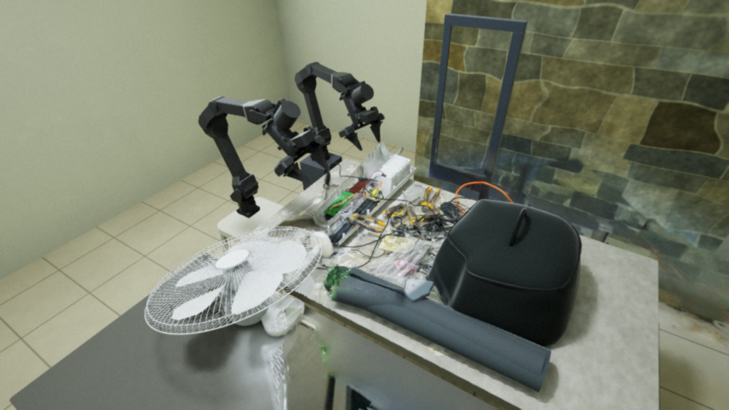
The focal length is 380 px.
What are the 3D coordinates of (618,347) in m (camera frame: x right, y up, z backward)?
(0.647, -0.364, -0.958)

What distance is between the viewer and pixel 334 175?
1633 millimetres

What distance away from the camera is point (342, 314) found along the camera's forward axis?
3.457ft

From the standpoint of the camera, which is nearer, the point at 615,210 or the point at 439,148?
the point at 615,210

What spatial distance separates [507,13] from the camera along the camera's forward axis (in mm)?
1642

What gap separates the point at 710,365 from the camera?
1.674 metres

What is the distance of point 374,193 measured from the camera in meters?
1.401

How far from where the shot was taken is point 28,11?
6.235 ft

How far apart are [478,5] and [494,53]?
8.77 inches

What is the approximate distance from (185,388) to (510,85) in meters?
1.294

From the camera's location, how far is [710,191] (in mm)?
1589

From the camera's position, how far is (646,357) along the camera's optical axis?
93.6 cm

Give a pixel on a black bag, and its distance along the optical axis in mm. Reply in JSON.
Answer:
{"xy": [502, 285], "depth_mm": 898}

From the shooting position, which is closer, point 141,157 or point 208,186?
point 141,157

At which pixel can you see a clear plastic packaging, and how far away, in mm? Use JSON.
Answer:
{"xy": [399, 271], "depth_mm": 1137}

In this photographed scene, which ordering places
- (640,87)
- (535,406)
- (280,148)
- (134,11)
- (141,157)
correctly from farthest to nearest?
(141,157) > (134,11) > (640,87) > (280,148) > (535,406)

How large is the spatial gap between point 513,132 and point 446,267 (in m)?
1.155

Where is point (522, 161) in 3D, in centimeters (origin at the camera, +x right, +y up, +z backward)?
(82.2, 22.8, -195.8)

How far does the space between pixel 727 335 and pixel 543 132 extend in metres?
1.302
